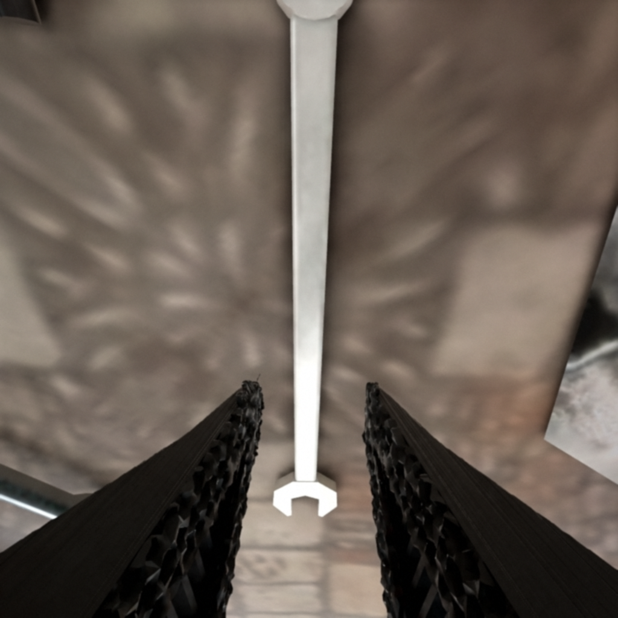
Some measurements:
### I want to know how far the spot at (131, 589) is from the camera.
(A) 3.3 centimetres
(B) 4.9 centimetres
(C) 2.2 centimetres
(D) 1.5 centimetres
A

### What distance separates the spot at (315, 269) from the camera?
(A) 37.2 centimetres
(B) 8.9 centimetres
(C) 18.2 centimetres
B

### Is the gap between the camera and the silver wrench seen at (313, 201) smaller than 4 centimetres?
(A) Yes
(B) No
B

